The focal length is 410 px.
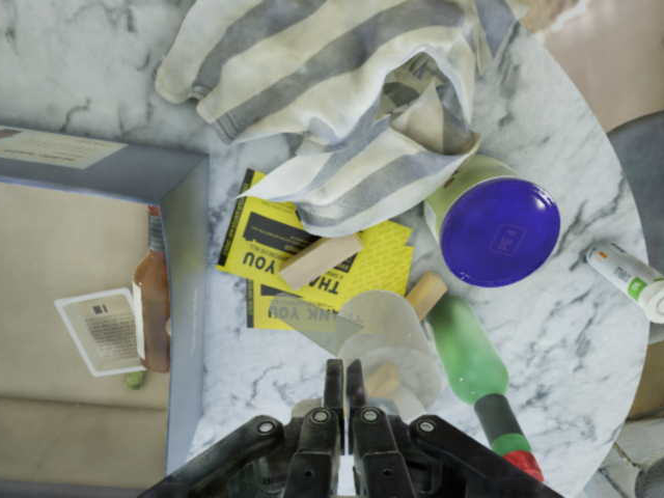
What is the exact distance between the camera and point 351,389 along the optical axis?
0.161 metres

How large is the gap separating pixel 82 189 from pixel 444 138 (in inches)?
9.16

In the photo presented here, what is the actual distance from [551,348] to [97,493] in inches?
18.47

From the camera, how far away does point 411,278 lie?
397 mm

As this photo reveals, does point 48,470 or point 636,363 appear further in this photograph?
point 636,363

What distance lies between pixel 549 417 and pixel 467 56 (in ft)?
1.431

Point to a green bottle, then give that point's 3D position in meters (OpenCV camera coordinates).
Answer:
[449, 321], at (0.107, 0.065, 0.372)

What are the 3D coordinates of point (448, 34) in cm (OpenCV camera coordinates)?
(6.5, -11.9, 22.8)

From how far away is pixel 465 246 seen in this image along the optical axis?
302 millimetres

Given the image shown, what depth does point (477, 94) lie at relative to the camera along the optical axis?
32.1 centimetres

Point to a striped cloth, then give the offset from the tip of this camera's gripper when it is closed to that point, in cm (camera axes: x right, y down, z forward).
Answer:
(283, 58), offset (-3.5, -17.5, 6.5)

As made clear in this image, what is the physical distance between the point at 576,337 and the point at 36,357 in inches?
22.19

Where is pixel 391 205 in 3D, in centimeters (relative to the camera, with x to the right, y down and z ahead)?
(4.6, -3.3, 31.2)

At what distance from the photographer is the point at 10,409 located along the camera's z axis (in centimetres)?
44.1

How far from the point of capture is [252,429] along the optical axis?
0.448ft

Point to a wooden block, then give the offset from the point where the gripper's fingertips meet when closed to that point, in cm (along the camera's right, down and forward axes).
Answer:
(326, 258), offset (-1.0, -5.0, 17.3)

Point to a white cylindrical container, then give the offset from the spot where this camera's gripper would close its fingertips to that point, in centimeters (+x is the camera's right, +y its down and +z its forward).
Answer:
(632, 270), offset (24.1, -4.1, 14.7)

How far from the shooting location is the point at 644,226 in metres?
0.716

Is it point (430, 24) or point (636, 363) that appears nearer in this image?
point (430, 24)

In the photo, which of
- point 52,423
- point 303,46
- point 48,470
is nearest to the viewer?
point 303,46

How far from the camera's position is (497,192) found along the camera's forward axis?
0.283 meters
